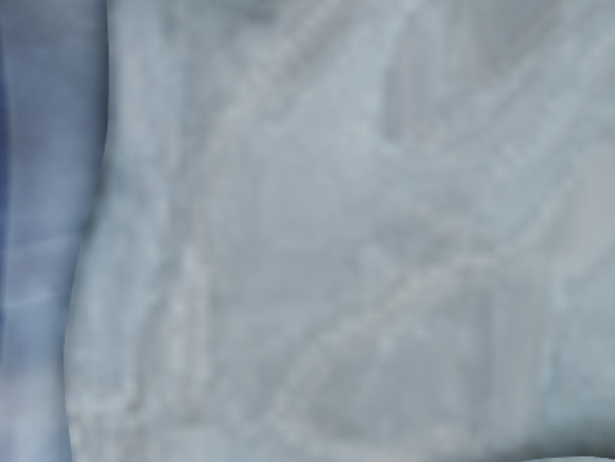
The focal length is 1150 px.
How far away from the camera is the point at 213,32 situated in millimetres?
88

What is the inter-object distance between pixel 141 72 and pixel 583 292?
0.039 metres

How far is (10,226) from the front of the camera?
0.098 m

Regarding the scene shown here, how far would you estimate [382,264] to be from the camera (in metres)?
0.091

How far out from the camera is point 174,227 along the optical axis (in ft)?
0.311

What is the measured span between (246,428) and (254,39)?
0.110 feet

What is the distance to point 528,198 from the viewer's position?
8.6 cm

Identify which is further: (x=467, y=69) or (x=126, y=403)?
(x=126, y=403)

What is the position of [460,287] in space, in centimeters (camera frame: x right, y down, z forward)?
(1.2, 0.4, 8.9)

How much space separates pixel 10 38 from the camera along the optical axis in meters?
0.089

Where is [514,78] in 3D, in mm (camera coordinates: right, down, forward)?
(15, -11, 83)

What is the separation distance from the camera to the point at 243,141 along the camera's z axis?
0.292ft

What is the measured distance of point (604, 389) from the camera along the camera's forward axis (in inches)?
3.52

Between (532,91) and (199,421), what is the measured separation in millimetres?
40

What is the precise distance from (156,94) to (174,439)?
3.1cm

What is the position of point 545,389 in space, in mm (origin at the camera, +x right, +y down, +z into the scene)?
(19, 13, 90)

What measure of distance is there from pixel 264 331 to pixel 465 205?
0.020 metres

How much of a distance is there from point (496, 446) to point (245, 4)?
0.130ft

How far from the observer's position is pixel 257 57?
3.40 inches
